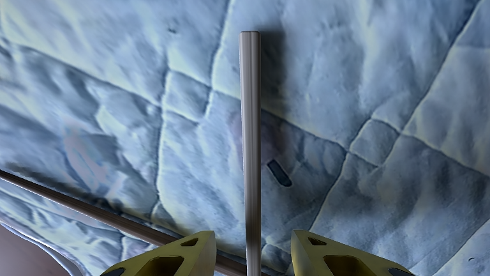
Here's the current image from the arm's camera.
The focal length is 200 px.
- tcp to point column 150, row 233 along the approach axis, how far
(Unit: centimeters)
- 0.7 cm
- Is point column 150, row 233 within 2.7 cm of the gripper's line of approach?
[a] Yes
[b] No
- [b] No
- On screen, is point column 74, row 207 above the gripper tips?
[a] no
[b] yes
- [b] yes
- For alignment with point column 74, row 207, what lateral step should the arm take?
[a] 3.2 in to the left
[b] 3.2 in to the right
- [a] 3.2 in to the left
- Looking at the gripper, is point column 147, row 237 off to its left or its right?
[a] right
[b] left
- [b] left
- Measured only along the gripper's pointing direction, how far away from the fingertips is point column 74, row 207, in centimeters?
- 0.6 cm
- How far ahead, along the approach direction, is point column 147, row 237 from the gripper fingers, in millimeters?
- 6 mm
